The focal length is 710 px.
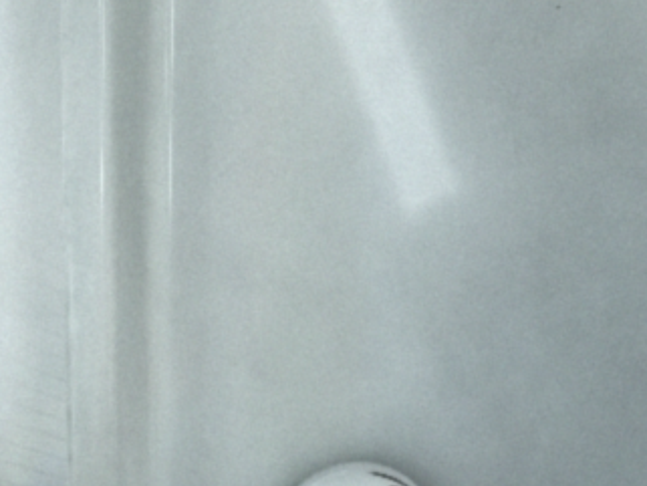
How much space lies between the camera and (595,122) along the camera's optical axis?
204 mm

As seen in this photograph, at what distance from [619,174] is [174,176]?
0.394ft

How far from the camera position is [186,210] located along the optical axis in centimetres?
19.4

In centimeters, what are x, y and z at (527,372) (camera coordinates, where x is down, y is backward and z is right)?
(3.8, -20.1, 5.5)

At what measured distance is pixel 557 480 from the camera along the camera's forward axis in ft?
0.659

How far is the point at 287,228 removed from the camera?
196 mm

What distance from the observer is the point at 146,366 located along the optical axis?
186mm

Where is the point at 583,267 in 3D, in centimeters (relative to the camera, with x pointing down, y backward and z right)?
(0.9, -20.3, 6.9)

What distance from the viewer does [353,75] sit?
19.9 cm

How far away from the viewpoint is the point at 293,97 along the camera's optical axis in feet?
0.647

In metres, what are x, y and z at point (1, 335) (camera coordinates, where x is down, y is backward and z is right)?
(0.027, -0.192, -0.093)

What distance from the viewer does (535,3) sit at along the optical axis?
0.669 ft

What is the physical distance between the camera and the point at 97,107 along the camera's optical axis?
0.541ft
